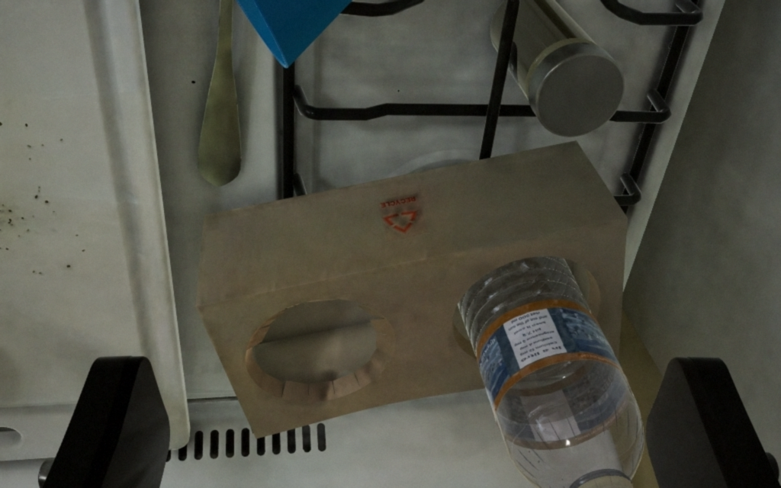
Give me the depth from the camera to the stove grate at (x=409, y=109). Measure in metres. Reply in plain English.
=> Maybe 0.40 m.
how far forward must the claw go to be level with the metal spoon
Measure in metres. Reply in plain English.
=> That'd be 0.26 m.
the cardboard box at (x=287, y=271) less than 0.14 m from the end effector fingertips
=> no
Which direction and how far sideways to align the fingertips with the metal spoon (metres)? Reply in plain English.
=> Around 0.10 m left.
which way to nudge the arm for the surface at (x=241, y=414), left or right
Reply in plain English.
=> Going by the photo, left.
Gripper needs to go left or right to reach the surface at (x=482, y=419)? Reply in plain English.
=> right
